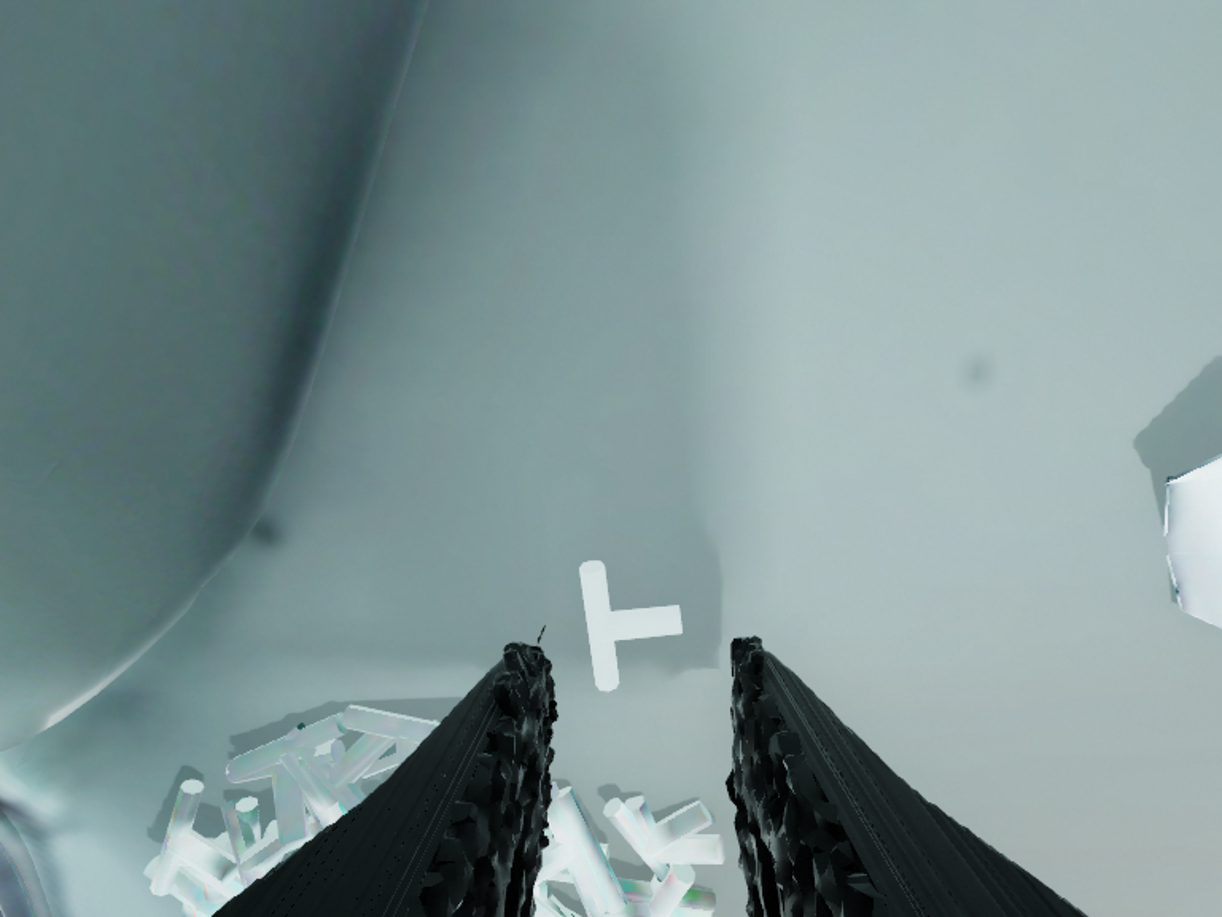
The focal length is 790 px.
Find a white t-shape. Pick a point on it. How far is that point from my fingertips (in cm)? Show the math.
Where the fingertips would meet: at (638, 687), depth ≈ 9.7 cm
White t-shape: at (603, 640), depth ≈ 10.2 cm
Ahead = object depth - fingertip depth = 10.2 - 9.7 = 0.5 cm
Right of the fingertips ≈ -0.4 cm
Down from the fingertips ≈ -0.4 cm
Total distance = sqrt(ahead^2 + right^2 + down^2) = sqrt(0.5^2 + (-0.4)^2 + (-0.4)^2) = 0.8 cm
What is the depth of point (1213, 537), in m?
0.10
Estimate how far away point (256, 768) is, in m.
0.11
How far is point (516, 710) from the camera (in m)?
0.08
